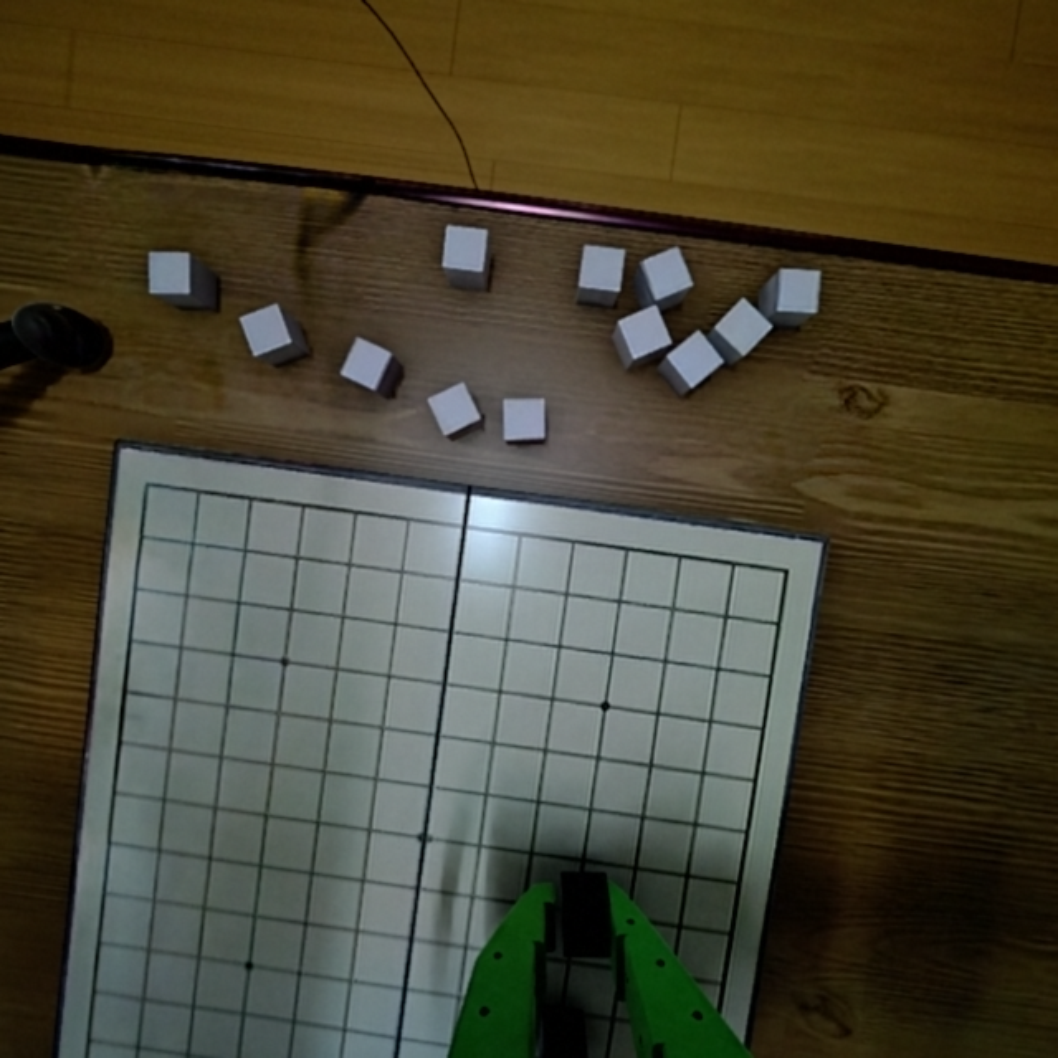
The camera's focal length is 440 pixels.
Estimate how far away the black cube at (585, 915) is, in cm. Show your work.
Actual span ≈ 1.0 cm
Edges: (562, 915), (610, 915)
Span in pixels = 610 − 562 = 48 px
Distance from the camera = focal length × actual span / span in pixels = 440 × 1.0 / 48 = 9.2 cm
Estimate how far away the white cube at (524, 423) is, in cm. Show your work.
Actual span ≈ 1.2 cm
Edges: (524, 398), (524, 444)
Span in pixels = 444 − 398 = 46 px
Distance from the camera = focal length × actual span / span in pixels = 440 × 1.2 / 46 = 11.5 cm
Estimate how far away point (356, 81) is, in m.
0.856
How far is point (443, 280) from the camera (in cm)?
12.7
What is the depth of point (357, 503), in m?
0.114
